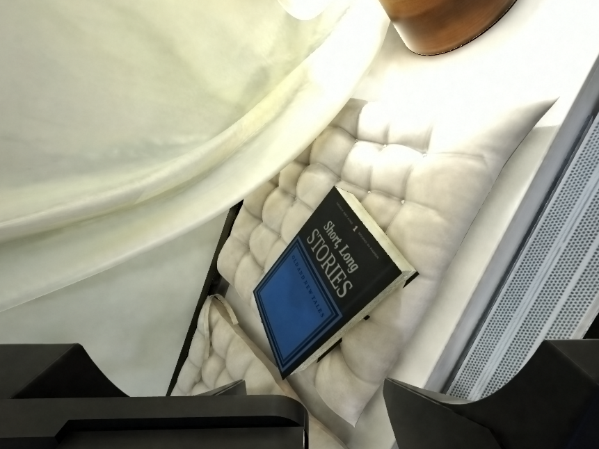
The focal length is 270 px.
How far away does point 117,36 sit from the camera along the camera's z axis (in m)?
0.324

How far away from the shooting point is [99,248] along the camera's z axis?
235 mm

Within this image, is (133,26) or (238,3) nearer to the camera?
(133,26)

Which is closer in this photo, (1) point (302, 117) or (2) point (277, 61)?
(1) point (302, 117)

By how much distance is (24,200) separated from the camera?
0.234 meters

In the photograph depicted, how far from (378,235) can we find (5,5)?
39.7 centimetres

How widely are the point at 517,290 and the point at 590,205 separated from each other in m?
0.162

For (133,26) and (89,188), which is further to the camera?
(133,26)

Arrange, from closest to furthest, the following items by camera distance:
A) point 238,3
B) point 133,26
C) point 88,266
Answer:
point 88,266, point 133,26, point 238,3

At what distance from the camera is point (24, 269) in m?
0.220

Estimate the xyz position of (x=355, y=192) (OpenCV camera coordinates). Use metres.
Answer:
(0.084, -0.041, 0.376)

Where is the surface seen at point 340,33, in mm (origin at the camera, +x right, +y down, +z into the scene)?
(66, -264, 400)

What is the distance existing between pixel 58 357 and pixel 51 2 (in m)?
0.382

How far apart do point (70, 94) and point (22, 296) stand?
8.10 inches

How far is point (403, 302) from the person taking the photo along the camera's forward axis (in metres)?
0.292

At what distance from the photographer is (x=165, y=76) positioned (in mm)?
352

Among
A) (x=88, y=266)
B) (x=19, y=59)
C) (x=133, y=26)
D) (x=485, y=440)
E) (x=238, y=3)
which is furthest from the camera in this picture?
(x=238, y=3)

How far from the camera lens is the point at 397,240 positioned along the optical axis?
0.302 m

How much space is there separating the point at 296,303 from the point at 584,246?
1.420 ft

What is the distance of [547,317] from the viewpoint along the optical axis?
370 mm

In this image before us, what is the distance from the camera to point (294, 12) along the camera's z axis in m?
0.364

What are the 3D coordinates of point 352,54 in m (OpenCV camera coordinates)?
(0.078, -0.223, 0.375)

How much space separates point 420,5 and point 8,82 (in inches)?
16.50
